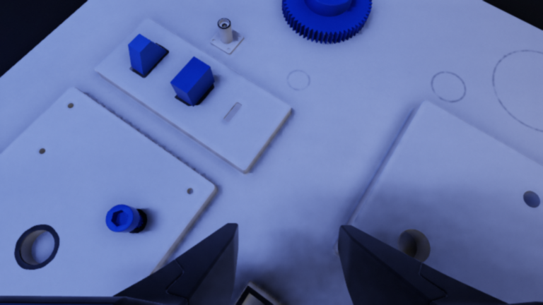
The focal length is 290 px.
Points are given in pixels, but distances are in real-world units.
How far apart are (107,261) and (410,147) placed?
174mm

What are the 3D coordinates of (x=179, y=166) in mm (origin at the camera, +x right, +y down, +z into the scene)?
(-52, 8, 164)

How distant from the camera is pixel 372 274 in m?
0.08

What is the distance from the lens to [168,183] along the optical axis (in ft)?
0.53

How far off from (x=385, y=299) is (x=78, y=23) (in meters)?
0.24

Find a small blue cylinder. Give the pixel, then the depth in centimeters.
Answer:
(118, 217), 14.1 centimeters

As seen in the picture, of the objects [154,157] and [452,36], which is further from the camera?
[452,36]

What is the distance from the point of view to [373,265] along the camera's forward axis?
0.08 meters

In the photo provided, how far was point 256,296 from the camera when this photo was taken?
0.440ft

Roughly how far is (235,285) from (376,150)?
114mm

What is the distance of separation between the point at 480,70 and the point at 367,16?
0.09m

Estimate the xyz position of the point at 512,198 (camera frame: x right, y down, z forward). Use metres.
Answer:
(0.132, 0.025, 0.159)

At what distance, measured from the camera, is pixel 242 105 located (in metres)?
0.18

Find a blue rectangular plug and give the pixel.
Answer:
(189, 76)

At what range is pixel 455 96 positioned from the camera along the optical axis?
193mm

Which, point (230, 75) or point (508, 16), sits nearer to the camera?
point (230, 75)

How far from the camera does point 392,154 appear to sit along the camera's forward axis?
0.17 metres

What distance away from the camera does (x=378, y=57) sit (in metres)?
0.20

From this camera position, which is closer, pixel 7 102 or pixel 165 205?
pixel 165 205
